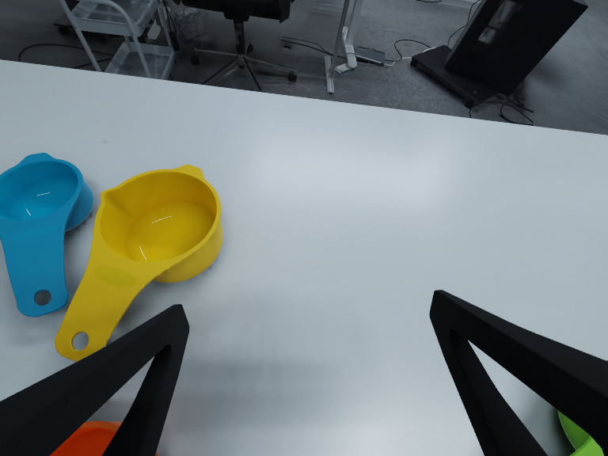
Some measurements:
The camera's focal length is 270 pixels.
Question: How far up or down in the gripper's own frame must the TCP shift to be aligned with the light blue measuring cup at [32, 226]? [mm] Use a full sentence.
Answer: The TCP, moving up or down in the gripper frame to center on the light blue measuring cup at [32, 226], needs to go 12 mm down.

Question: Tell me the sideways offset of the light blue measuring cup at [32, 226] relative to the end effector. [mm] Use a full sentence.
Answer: Centering the tool tip on the light blue measuring cup at [32, 226] calls for a sideways translation of 202 mm to the left.

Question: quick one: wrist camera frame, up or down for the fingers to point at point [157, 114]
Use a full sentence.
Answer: For pointing at point [157, 114], the required shift in the wrist image is up.

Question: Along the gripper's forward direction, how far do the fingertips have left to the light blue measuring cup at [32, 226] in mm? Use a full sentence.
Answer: The remaining forward travel before the fingers are even with the light blue measuring cup at [32, 226] is 100 mm.

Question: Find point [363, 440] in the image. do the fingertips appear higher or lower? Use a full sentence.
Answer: In the image, the fingertips appear higher than point [363, 440].

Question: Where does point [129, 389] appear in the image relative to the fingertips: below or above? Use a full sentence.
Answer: Point [129, 389] appears below the fingertips in the image.

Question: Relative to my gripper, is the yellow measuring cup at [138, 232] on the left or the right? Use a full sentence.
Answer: To grasp the yellow measuring cup at [138, 232], the jaws have to slide left.

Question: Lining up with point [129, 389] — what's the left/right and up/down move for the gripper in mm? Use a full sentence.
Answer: In the plane at right angles to the fingers, the tool must move to align with point [129, 389] by 122 mm to the left and 105 mm down.

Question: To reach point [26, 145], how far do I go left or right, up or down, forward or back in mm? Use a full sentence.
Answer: The move that takes the tool tip to point [26, 145], in its own frame, is 282 mm to the left, 28 mm up and 208 mm forward.

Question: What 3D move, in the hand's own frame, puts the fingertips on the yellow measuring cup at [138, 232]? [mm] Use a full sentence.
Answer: In gripper coordinates, the offset from the fingertips to the yellow measuring cup at [138, 232] is 144 mm to the left, 32 mm down and 128 mm forward.

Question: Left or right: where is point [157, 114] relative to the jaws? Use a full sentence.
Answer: With respect to the fingers, point [157, 114] is located on the left.

